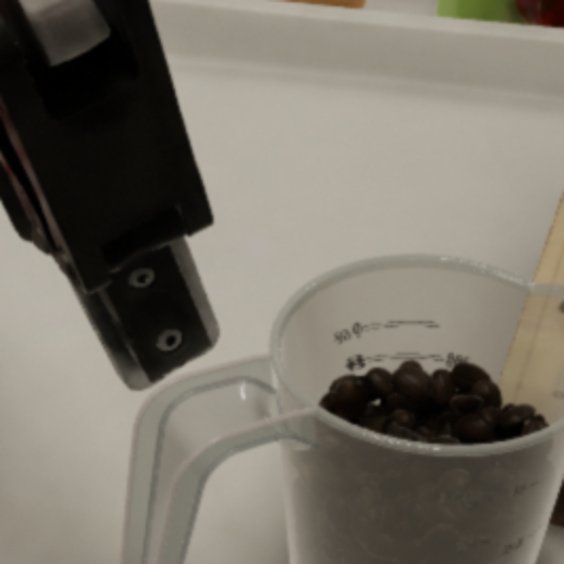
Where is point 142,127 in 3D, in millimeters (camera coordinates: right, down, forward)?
(-20, -22, 232)

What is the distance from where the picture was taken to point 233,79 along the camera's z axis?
26.89 inches

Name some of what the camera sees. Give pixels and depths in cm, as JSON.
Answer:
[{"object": "clear jug", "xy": [434, 548], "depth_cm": 37.4}]

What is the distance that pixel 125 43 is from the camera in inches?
8.77

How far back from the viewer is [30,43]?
221 millimetres

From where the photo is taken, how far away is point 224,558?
441 mm

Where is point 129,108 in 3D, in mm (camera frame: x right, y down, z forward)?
(-22, -25, 228)

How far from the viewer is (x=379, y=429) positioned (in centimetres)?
42.3

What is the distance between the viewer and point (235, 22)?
687 millimetres

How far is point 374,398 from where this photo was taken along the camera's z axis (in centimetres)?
42.9

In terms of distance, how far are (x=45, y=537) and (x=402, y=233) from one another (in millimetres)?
202

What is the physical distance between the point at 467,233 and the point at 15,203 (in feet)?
0.93

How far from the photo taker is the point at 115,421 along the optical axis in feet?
1.61
